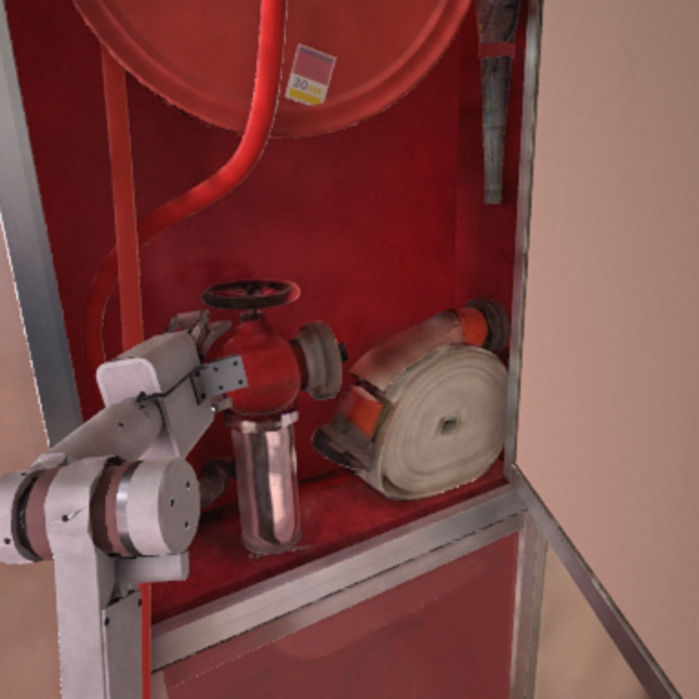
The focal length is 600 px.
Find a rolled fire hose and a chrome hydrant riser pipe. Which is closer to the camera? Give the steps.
Rolled fire hose: pixel (446, 390), depth ~ 90.4 cm
Chrome hydrant riser pipe: pixel (277, 494), depth ~ 80.1 cm
Depths: 80.1 < 90.4
Answer: chrome hydrant riser pipe
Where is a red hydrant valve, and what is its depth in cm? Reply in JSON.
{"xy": [303, 368], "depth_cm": 77.5}
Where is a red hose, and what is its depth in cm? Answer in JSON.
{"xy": [111, 71], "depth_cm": 59.2}
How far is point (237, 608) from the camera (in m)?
0.731
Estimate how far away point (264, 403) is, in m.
0.743
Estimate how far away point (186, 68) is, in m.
0.582
